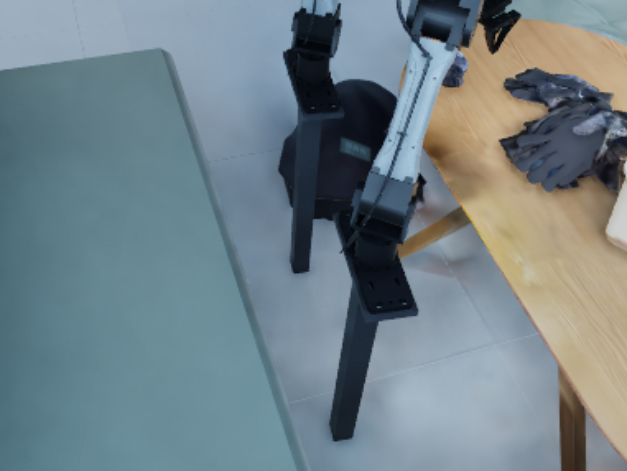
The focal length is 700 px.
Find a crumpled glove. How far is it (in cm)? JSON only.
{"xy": [614, 124], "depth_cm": 123.5}
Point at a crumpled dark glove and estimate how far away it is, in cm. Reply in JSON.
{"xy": [542, 129], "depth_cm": 124.7}
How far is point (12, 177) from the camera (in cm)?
140.6
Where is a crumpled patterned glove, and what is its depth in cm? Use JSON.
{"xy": [571, 88], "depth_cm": 136.0}
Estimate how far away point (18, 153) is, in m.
1.452
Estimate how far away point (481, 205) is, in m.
1.179
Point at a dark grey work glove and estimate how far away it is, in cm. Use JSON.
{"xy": [575, 158], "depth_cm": 119.6}
